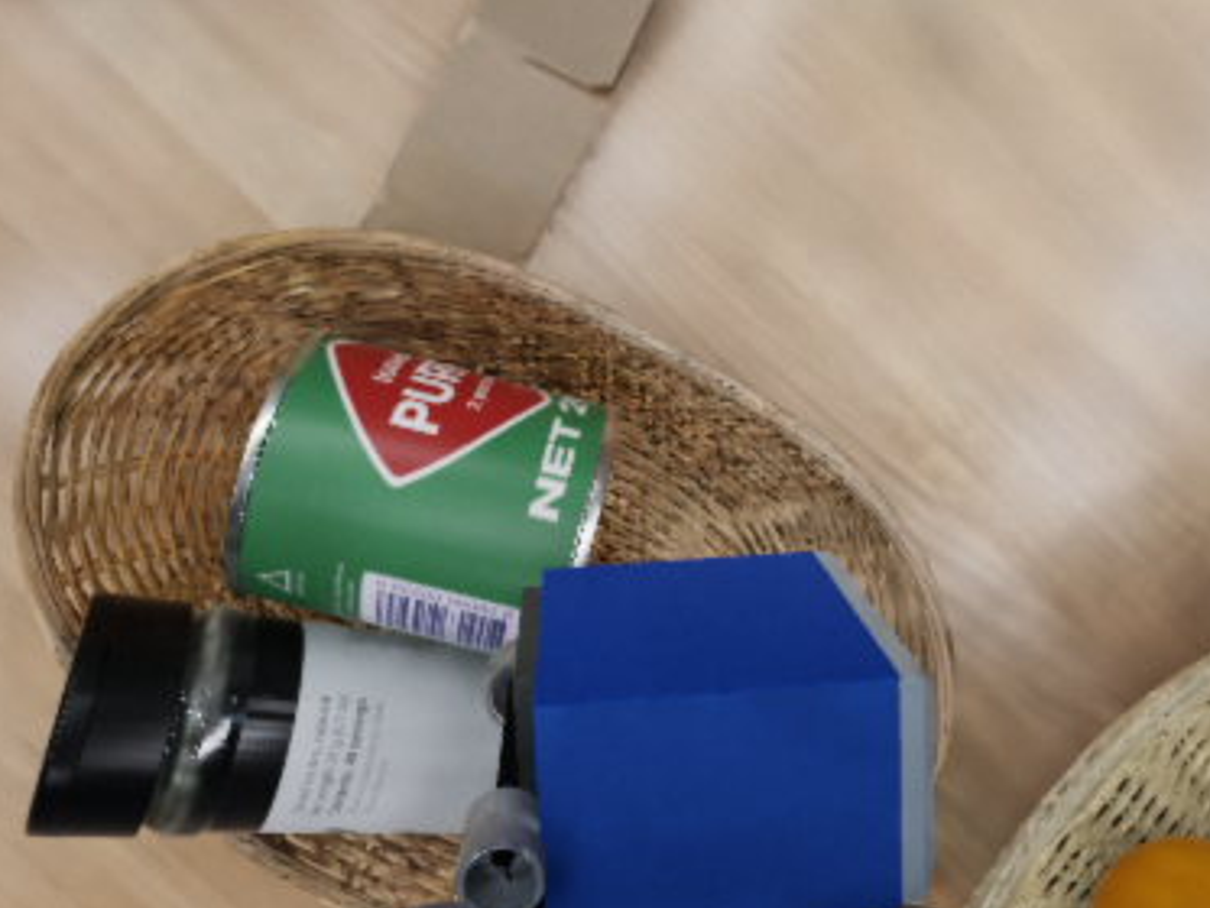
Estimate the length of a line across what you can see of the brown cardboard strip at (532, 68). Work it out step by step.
Physical size ≈ 4.3 cm
Endpoints: (461, 35), (608, 103)
Size in pixels = √((608 − 461)² + (103 − 35)²) = 162 px
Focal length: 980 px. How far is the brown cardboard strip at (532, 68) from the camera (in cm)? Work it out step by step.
Distance = focal length × physical size / size in pixels = 980 × 4.3 / 162 = 26.0 cm
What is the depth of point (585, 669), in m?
0.135
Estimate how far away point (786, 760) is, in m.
0.129
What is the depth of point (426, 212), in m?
0.270
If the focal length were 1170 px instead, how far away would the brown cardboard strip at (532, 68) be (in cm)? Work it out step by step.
Distance = focal length × physical size / size in pixels = 1170 × 4.3 / 162 = 31.1 cm
